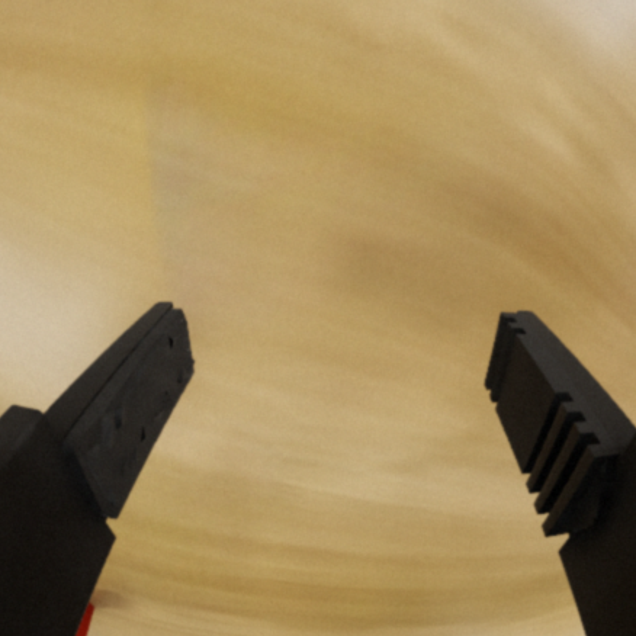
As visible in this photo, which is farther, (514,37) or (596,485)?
(514,37)

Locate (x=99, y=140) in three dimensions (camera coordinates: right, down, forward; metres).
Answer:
(-0.065, -0.052, 0.095)

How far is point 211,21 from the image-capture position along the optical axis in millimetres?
88

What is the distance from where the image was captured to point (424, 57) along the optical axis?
0.097 metres

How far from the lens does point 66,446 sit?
0.038 metres

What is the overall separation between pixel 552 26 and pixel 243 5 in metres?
0.106

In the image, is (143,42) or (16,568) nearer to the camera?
(16,568)

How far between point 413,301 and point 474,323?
2.4 centimetres

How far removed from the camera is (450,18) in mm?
93

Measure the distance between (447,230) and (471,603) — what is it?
22.2cm

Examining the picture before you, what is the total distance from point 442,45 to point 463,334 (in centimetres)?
9.5

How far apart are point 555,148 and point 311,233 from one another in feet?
0.295

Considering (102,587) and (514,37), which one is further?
(102,587)

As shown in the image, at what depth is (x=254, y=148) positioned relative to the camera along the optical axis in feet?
0.333

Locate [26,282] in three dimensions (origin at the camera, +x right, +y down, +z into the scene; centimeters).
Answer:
(-9.5, -1.2, 10.3)

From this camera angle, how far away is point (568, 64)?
0.100 metres

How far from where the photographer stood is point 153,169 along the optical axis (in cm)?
10.0

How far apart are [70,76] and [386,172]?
0.103m

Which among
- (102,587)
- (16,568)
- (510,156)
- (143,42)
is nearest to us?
(16,568)

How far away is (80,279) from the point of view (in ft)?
0.348

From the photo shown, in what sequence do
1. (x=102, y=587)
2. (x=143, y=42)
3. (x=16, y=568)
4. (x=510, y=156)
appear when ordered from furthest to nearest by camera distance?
(x=102, y=587), (x=510, y=156), (x=143, y=42), (x=16, y=568)

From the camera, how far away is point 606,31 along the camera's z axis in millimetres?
95

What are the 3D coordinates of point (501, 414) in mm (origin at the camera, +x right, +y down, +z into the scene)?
(32, 17, 62)
